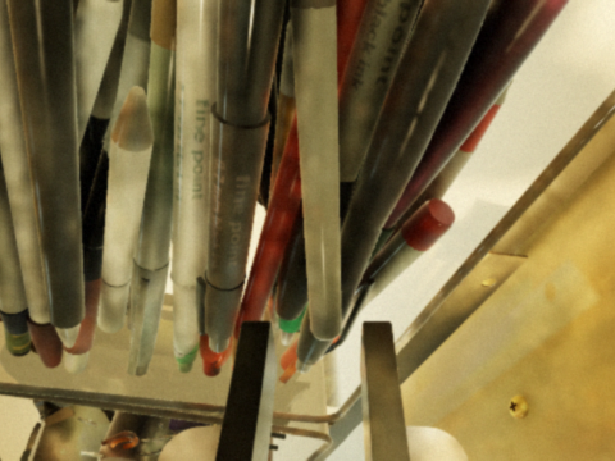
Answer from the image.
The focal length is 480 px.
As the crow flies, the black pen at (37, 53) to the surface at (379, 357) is 9.2 cm.
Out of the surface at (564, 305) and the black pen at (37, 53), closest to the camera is the black pen at (37, 53).
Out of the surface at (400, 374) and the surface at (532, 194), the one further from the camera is the surface at (400, 374).
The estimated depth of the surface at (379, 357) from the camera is 10.7 cm.
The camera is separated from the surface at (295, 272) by 12.8 cm.
